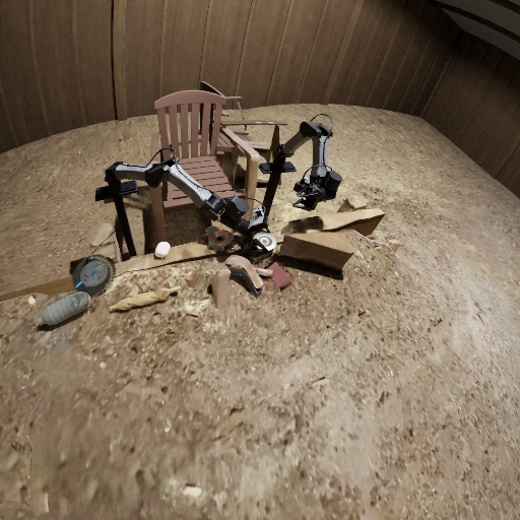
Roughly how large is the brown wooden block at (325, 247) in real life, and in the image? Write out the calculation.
True size ≈ 27.7 cm
Edge pixels: (284, 236), (352, 255)
Size in the image = √((352 − 284)² + (255 − 236)²) = 71 px
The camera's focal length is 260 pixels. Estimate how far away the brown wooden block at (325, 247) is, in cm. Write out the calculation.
Distance = focal length × true size ÷ size in the image = 260 × 27.7 ÷ 71 = 101.4 cm
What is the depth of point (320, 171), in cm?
104.3
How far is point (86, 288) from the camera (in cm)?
75.6
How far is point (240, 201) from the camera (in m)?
0.873
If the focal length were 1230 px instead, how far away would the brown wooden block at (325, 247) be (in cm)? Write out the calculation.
Distance = focal length × true size ÷ size in the image = 1230 × 27.7 ÷ 71 = 479.9 cm
